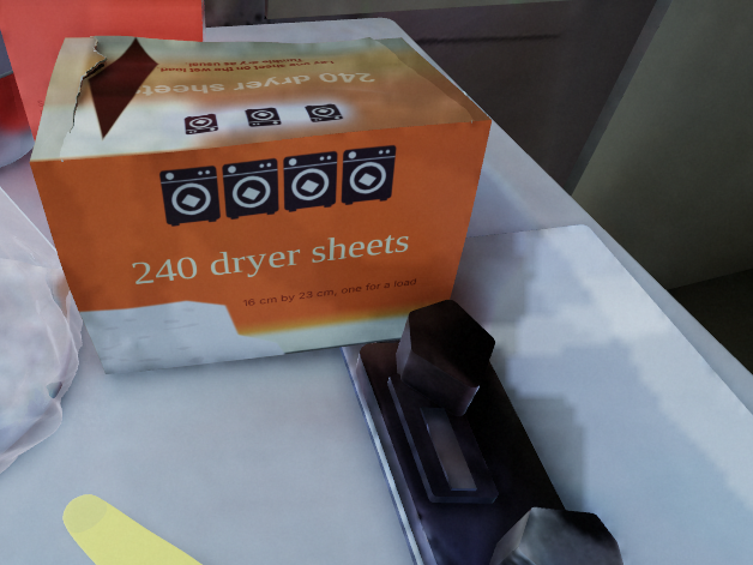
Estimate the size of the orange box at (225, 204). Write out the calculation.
True size ≈ 17.5 cm
Endpoints: (42, 204), (473, 206)
Size in pixels = √((473 − 42)² + (206 − 204)²) = 431 px
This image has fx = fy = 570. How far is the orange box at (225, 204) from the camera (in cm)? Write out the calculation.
Distance from the camera = focal length × true size ÷ size in pixels = 570 × 17.5 ÷ 431 = 23.1 cm
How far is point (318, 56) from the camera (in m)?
0.268
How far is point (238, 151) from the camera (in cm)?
20.8
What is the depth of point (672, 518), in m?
0.250
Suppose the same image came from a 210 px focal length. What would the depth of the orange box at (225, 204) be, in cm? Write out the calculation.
Distance from the camera = focal length × true size ÷ size in pixels = 210 × 17.5 ÷ 431 = 8.5 cm
